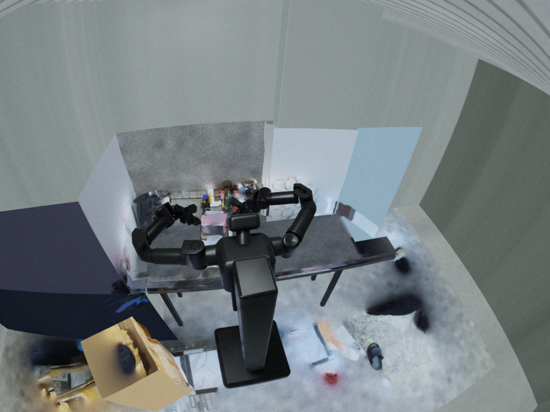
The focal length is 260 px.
Question: How far off is the taped cardboard box seen at 112,353 from whoever took this picture?
Answer: The camera is 1128 millimetres from the taped cardboard box seen at 112,353.

Question: What distance is point 204,198 from the camera at?
Answer: Around 1845 millimetres.

Question: Could you estimate how much farther point 254,204 is from the camera than point 221,263?
Answer: My estimate is 445 millimetres.

Question: How far does point 108,365 lie from the point of view of this shot?
Answer: About 1066 millimetres from the camera.

Question: So how far away from us is point 120,401 in this picture?
Answer: I'd estimate 1048 millimetres.

Question: I want to know how far point 110,354 is from the camera.
Answer: The depth is 1122 millimetres.

Question: How far away from the viewer does point 232,242 sit?
Answer: Roughly 1165 millimetres from the viewpoint.

